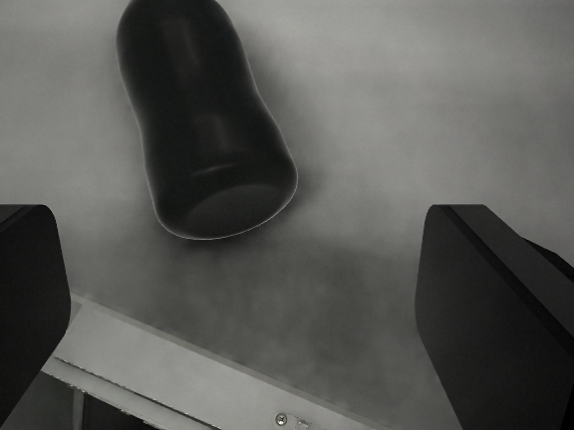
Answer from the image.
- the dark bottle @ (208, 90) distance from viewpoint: 0.096m
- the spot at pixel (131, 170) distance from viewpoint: 0.121m
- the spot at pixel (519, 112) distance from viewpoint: 0.144m
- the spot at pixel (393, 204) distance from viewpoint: 0.124m
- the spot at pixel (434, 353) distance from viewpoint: 0.068m
